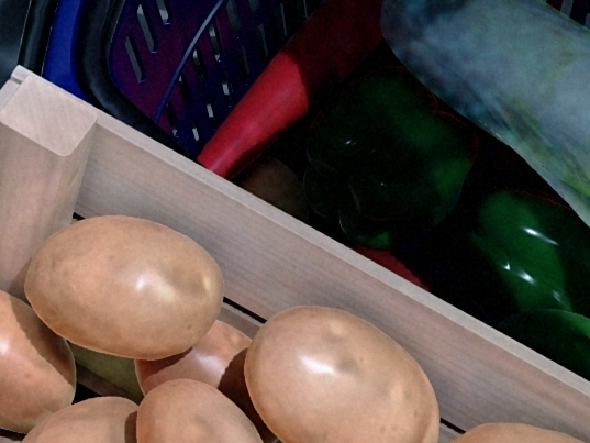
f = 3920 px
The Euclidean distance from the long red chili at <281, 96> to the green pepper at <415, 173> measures 0.08m.
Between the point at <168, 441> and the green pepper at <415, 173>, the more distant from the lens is the green pepper at <415, 173>.
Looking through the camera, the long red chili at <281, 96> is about 1.97m away.
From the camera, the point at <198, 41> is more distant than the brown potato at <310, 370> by 0.40m.
